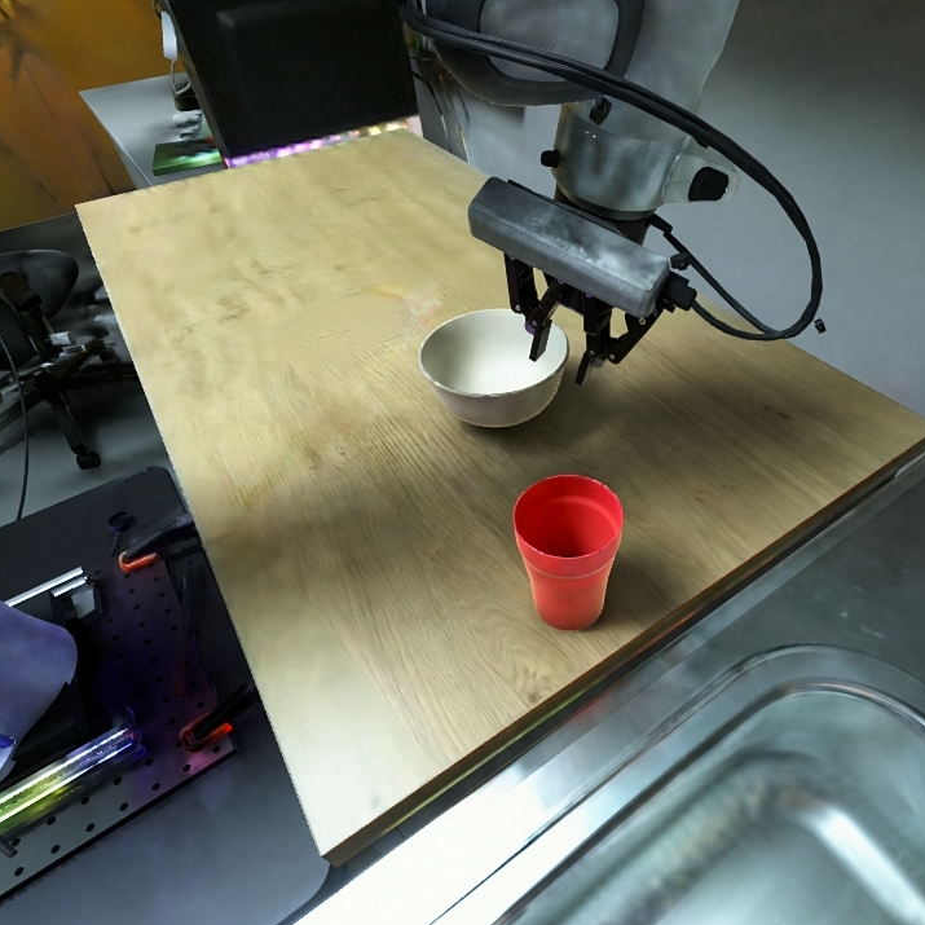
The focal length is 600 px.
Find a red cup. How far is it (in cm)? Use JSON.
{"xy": [573, 509], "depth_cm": 44.2}
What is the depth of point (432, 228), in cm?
95.5
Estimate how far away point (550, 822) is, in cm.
37.4
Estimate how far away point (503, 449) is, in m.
0.598
